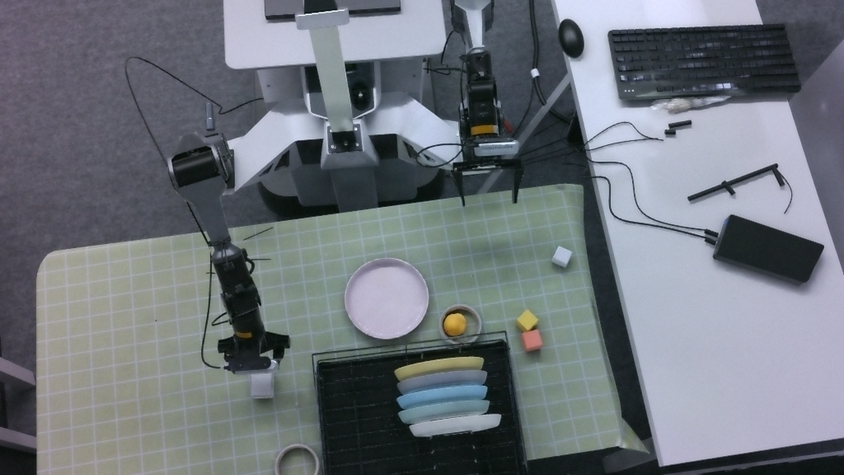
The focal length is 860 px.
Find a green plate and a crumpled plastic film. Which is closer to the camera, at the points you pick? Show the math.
Green plate: at (407, 417), depth ~ 167.2 cm
Crumpled plastic film: at (696, 101), depth ~ 204.8 cm
Depths: 167.2 < 204.8
Closer: green plate
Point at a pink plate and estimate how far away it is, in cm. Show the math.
Position in the image: (383, 311)
Edges: (344, 298), (428, 298)
Span in the image = 428 - 344 = 84 px
Physical span ~ 18.4 cm
Distance = focal length * physical span / span in the image = 860 * 18.4 / 84 = 188.4 cm
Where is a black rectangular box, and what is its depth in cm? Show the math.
Position in the image: (797, 255)
Edges: (719, 235), (815, 267)
Span in the image = sqrt((815 - 719)**2 + (267 - 235)**2) = 101 px
Physical span ~ 21.6 cm
Distance = focal length * physical span / span in the image = 860 * 21.6 / 101 = 183.9 cm
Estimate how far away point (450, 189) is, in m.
2.77
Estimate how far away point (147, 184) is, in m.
2.77
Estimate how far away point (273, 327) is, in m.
1.88
